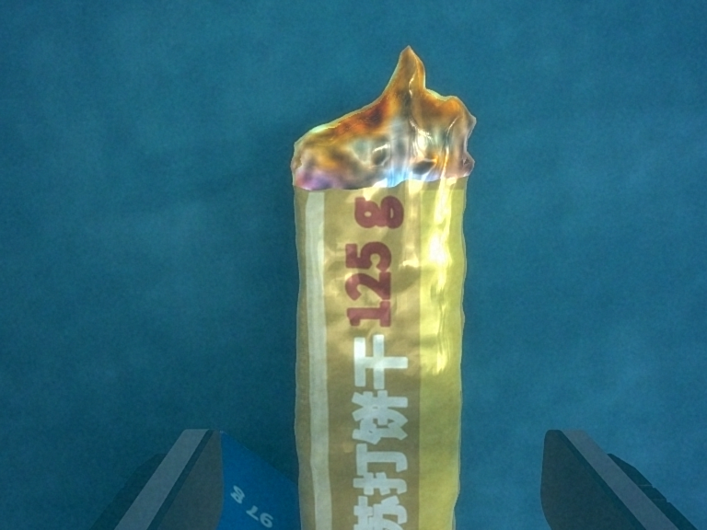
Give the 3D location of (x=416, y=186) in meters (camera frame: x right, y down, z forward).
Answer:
(0.016, -0.019, 0.113)

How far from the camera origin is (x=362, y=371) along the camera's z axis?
122 mm

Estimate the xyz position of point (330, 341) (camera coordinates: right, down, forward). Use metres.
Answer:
(-0.006, 0.020, 0.121)

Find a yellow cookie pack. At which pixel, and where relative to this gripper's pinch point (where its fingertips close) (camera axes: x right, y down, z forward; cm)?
(381,322), offset (0.1, -3.1, 1.3)

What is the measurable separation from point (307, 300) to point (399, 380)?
3.2 cm

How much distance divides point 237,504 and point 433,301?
0.098 m

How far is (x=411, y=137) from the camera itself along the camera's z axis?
0.359 feet

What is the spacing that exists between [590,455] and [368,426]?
2.16 inches

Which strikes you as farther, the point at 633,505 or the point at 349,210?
the point at 349,210

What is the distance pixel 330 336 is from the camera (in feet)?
0.397

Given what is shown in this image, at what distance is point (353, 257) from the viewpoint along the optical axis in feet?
0.385

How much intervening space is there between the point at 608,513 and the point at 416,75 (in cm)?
9.6

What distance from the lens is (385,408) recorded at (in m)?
0.123

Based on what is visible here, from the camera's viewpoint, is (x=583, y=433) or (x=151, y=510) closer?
(x=151, y=510)

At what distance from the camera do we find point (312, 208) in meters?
0.116

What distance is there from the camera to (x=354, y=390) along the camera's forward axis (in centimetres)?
12.3

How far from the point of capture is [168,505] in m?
0.076

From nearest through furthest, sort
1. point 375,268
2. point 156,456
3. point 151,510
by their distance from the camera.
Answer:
point 151,510, point 156,456, point 375,268
